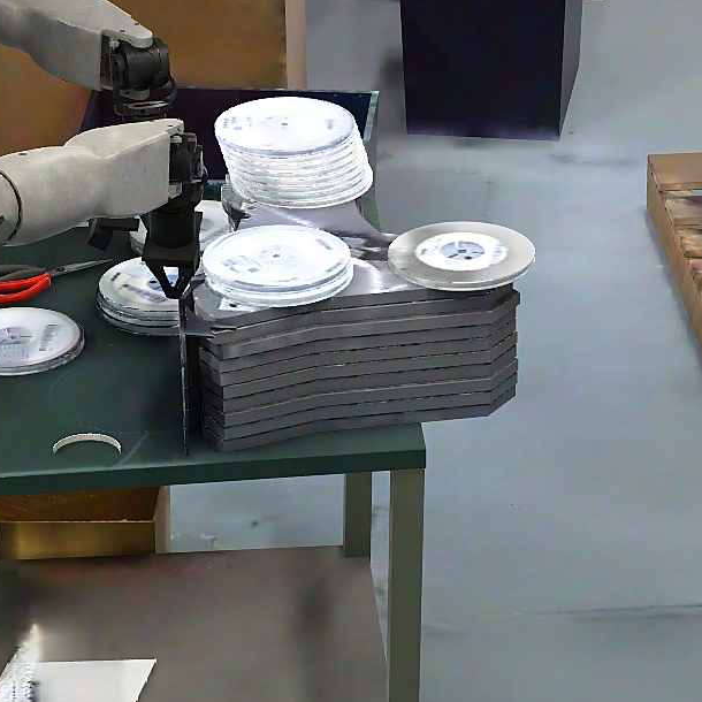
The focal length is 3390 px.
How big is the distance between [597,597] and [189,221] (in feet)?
4.02

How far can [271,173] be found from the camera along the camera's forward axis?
13.854 feet

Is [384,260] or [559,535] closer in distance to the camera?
[384,260]

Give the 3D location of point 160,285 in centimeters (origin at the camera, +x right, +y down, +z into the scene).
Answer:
(-24.7, -8.4, 438.6)

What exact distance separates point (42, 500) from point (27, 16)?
1028 mm

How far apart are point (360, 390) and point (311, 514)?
1333mm

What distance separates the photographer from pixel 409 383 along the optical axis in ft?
13.40

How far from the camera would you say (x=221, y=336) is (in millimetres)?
3979

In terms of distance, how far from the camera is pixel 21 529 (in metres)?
4.96

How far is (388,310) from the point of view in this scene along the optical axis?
403.4 cm

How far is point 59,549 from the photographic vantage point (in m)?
4.97

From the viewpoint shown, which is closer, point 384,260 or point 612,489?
point 384,260

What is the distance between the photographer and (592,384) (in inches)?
227.65

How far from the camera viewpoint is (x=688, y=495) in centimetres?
542.2

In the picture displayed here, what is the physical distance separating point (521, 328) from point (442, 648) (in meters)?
1.10

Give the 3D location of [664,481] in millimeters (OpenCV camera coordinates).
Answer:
(506, 211, 5465)

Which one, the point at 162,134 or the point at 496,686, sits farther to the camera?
the point at 496,686

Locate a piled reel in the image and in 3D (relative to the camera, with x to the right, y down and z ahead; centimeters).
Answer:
(315,296), at (-4.1, -6.5, 400.3)
